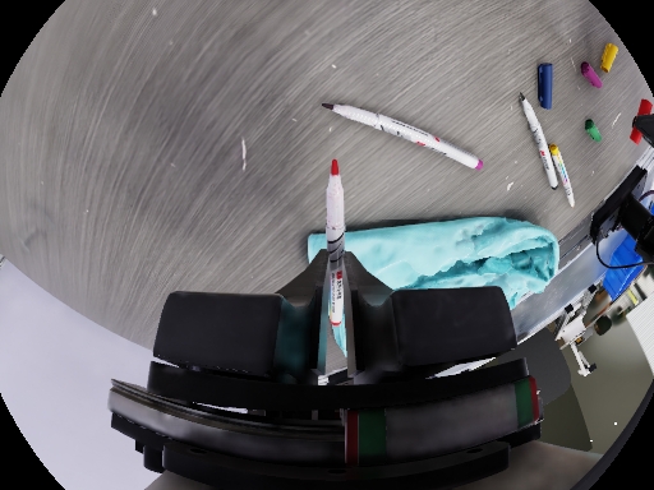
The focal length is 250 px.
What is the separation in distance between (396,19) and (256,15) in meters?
0.083

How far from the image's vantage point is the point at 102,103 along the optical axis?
0.104m

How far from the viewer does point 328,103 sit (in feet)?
0.441

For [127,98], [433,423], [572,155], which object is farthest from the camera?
[572,155]

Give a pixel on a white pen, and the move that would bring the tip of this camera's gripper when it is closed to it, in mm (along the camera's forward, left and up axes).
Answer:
(547, 162), offset (24, -213, 83)

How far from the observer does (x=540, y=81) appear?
0.117 metres

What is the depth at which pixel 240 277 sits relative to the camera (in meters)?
0.239

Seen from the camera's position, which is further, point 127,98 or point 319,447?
point 127,98

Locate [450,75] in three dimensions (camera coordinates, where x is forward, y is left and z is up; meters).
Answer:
(0.127, -0.085, 0.116)

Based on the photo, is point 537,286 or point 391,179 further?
point 537,286

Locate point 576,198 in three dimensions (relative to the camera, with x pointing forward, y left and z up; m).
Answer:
(0.213, -0.346, 0.065)

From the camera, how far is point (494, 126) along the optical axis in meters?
0.153

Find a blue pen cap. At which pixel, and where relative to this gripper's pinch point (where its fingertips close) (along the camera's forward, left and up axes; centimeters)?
(544,86), offset (-2.7, -17.4, 13.3)

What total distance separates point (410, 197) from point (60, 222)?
14.29 inches

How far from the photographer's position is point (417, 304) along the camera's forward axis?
0.114ft

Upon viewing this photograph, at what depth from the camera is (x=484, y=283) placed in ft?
0.831

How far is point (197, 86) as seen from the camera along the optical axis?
11.8 cm

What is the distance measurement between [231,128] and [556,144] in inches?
11.82

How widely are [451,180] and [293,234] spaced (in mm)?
143
